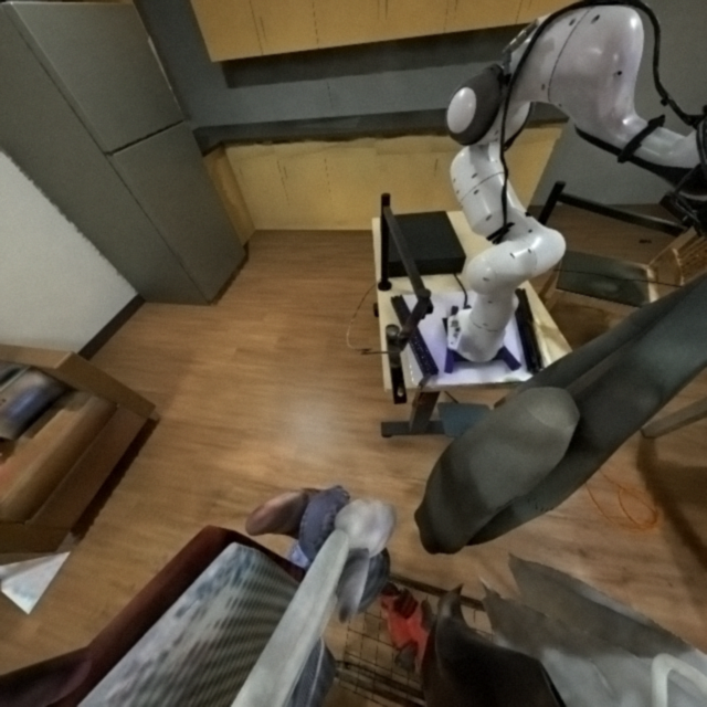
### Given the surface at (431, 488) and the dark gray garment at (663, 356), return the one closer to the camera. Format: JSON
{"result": "dark gray garment at (663, 356)"}

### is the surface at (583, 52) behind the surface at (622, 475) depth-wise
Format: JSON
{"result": false}

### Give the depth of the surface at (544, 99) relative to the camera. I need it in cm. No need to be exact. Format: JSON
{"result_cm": 48}

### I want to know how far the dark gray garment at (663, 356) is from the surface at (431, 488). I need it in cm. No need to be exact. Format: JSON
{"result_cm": 34}

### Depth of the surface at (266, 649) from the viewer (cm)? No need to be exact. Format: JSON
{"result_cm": 14}

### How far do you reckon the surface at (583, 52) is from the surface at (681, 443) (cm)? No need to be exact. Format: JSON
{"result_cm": 193}

